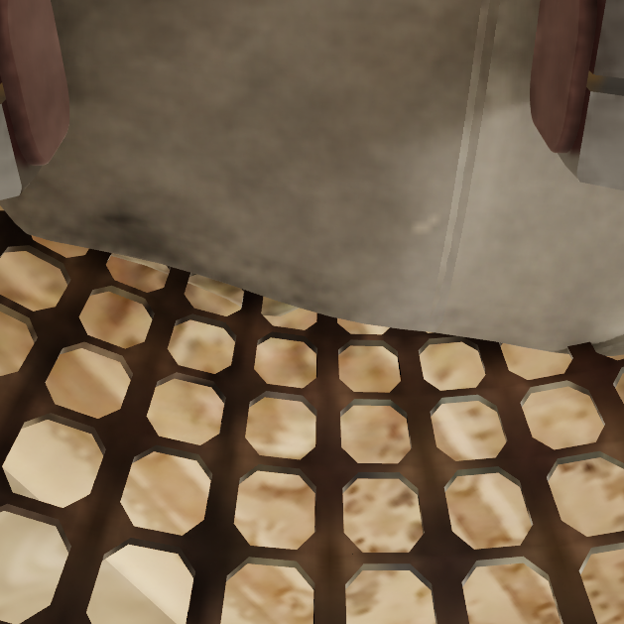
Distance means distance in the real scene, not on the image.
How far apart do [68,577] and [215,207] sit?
0.098 meters

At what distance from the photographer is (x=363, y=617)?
55.5 cm

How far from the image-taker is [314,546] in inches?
7.02

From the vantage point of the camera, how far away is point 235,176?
19.4 cm

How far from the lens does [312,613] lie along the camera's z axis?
55.2cm

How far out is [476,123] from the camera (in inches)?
7.06

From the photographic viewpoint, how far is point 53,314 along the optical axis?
206mm

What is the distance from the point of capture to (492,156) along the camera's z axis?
186 mm

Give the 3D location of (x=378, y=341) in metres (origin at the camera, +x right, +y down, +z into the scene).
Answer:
(0.022, 0.010, 0.239)

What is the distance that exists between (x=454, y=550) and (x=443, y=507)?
12 millimetres

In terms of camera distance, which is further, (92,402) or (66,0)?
(92,402)

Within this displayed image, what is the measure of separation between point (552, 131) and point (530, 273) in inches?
3.47

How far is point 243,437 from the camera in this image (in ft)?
0.654

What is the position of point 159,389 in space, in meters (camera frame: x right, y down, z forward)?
(-0.091, 0.046, 0.436)

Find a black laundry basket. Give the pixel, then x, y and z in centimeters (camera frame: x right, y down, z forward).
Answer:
(91, 525), at (-5.0, 4.8, 16.7)

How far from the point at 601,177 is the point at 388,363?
0.316 m

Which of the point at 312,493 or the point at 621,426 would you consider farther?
the point at 312,493

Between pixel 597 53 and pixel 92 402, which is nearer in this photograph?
pixel 597 53
